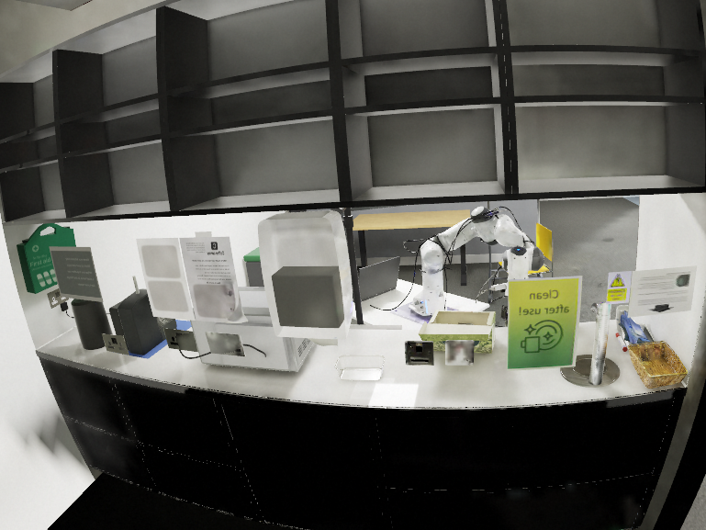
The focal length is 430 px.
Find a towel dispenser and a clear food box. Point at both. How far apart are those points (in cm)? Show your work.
Towel dispenser: pixel (286, 258), depth ≈ 137.2 cm
Clear food box: pixel (364, 371), depth ≈ 144.9 cm
Gap in the image plane ≈ 47.7 cm
Depth gap = 144.9 - 137.2 = 7.7 cm
Distance = √(gap in the image plane² + depth gap²) = √(47.7² + 7.7²) = 48.3 cm
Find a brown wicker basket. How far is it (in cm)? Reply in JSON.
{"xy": [651, 367], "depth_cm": 131.2}
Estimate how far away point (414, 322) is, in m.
2.249
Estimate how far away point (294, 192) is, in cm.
146.0
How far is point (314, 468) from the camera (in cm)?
140.9
